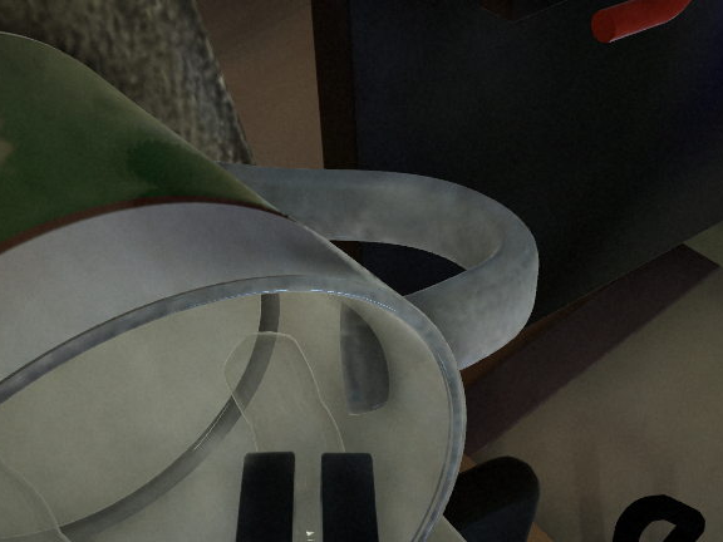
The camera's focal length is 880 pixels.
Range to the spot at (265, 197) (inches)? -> Approximately 7.0 inches.
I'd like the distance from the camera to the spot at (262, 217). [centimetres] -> About 10.8 centimetres from the camera.
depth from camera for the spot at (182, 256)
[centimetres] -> About 9.2 centimetres.
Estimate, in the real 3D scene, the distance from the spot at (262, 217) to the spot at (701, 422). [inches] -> They're about 78.9 inches apart.
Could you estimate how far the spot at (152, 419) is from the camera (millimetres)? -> Roughly 178 millimetres from the viewpoint.
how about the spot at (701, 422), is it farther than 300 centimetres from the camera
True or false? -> False.
